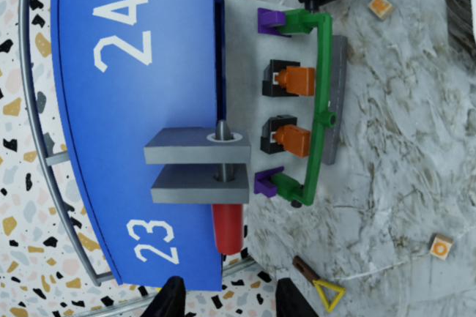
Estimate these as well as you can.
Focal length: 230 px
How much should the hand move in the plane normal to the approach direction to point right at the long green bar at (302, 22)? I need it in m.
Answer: Right: 0.068 m, then up: 0.140 m
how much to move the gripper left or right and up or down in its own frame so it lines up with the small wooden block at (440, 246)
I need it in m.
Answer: Right: 0.286 m, then down: 0.089 m
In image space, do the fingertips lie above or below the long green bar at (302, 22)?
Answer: Below
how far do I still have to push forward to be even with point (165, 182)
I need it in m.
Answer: Approx. 0.031 m
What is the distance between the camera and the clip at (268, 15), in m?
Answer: Approx. 0.192 m
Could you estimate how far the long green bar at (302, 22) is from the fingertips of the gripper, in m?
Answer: Approx. 0.237 m
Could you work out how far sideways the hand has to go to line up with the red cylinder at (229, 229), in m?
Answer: Left: 0.002 m
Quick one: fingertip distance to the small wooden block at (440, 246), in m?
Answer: Approx. 0.314 m
